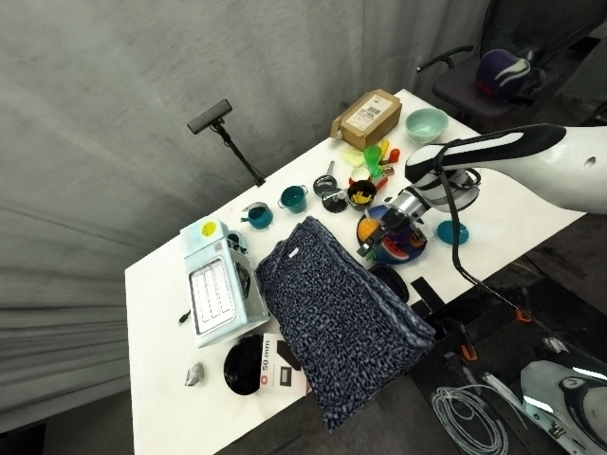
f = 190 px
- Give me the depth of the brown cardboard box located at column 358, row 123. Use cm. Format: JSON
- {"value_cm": 86.5}
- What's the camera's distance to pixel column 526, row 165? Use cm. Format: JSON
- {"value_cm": 27.1}
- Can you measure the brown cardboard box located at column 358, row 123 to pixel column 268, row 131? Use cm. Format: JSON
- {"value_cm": 50.3}
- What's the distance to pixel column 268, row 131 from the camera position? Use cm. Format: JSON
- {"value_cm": 106.9}
